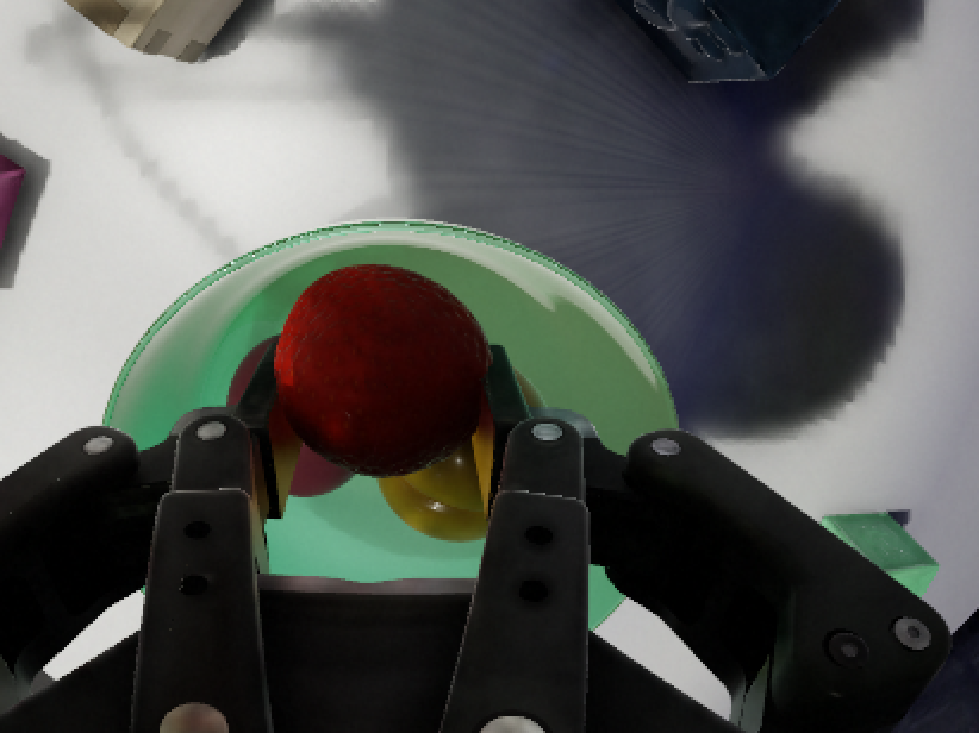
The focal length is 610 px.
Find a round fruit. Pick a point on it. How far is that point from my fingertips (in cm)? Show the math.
Where the fingertips would meet: pixel (386, 385), depth ~ 14.0 cm
Round fruit: pixel (341, 360), depth ~ 10.5 cm
Ahead = object depth - fingertip depth = 10.5 - 14.0 = -3.5 cm
Right of the fingertips ~ -0.7 cm
Down from the fingertips ~ -0.8 cm
Straight-line distance = sqrt(ahead**2 + right**2 + down**2) = sqrt((-3.5)**2 + (-0.7)**2 + (-0.8)**2) = 3.7 cm
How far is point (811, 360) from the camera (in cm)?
22.0
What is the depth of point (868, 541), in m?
0.227
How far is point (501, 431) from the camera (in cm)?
10.1
